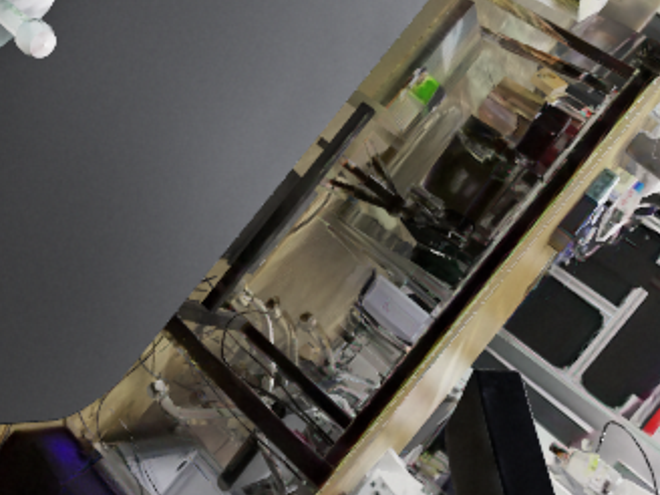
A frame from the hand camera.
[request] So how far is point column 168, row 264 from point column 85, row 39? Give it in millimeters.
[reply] Looks like 212 millimetres.
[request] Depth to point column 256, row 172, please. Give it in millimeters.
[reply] I'd say 487 millimetres.
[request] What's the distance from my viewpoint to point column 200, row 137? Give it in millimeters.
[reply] Approximately 403 millimetres.
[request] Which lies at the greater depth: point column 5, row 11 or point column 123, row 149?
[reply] point column 123, row 149
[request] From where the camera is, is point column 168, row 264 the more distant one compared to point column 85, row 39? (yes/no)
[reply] Yes
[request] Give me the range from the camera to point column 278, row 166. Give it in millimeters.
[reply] It's 508 millimetres away.
